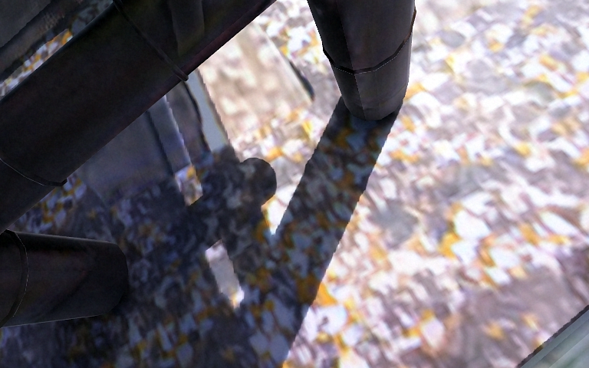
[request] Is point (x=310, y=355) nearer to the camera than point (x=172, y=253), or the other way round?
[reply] point (x=310, y=355)
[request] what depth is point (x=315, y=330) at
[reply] approx. 7.5 in
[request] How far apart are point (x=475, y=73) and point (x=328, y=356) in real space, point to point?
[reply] approx. 6.8 in
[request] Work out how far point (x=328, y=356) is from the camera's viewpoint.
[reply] approx. 7.3 in
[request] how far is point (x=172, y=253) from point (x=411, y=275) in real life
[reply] approx. 5.5 in
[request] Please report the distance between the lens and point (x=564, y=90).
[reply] approx. 7.4 in
